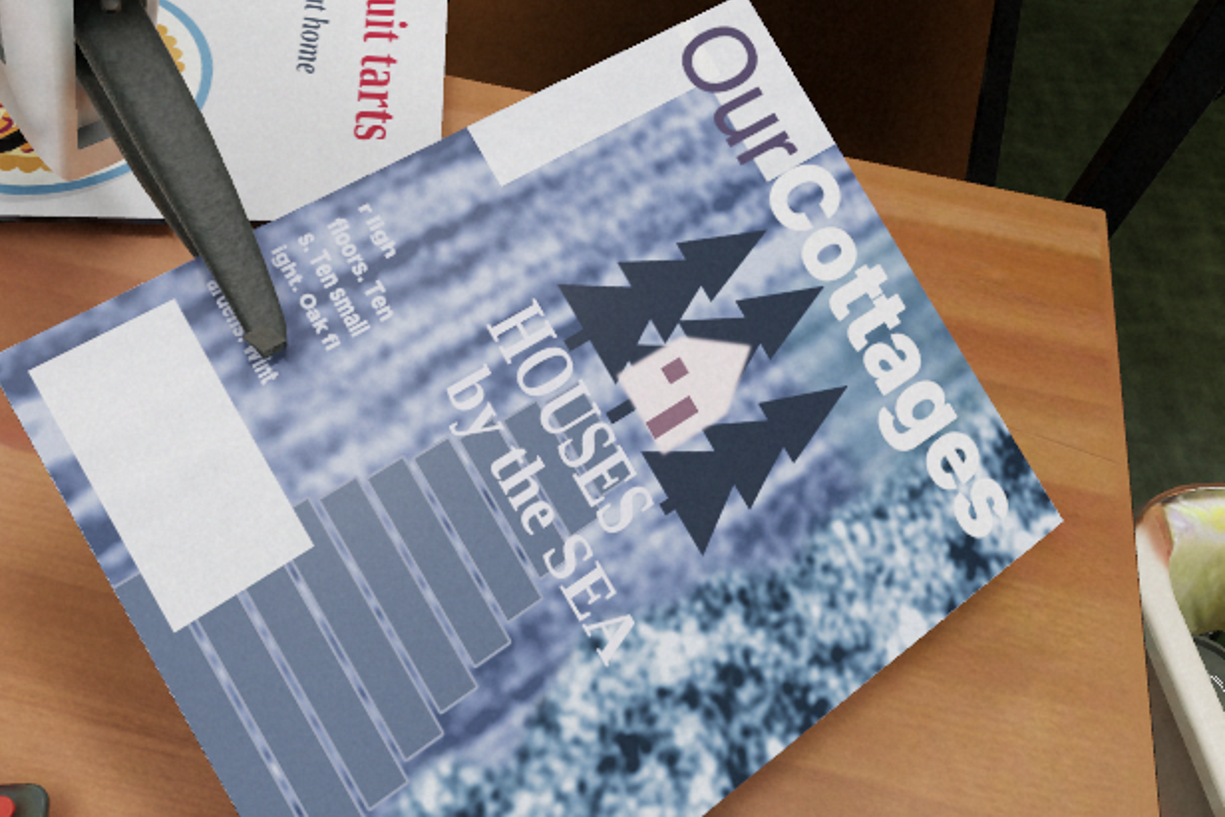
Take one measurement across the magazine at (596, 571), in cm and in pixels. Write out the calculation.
Physical size ≈ 21.5 cm
Edge pixels: (374, 171), (723, 798)
Size in pixels = sqrt((723 - 374)^2 + (798 - 171)^2) = 718 px
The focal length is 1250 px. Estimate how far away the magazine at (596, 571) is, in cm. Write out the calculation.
Distance = focal length * physical size / size in pixels = 1250 * 21.5 / 718 = 37.4 cm
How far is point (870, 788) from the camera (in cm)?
40.9
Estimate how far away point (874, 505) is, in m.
0.404
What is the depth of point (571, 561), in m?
0.371
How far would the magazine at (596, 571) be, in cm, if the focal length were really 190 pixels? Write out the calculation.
Distance = focal length * physical size / size in pixels = 190 * 21.5 / 718 = 5.7 cm
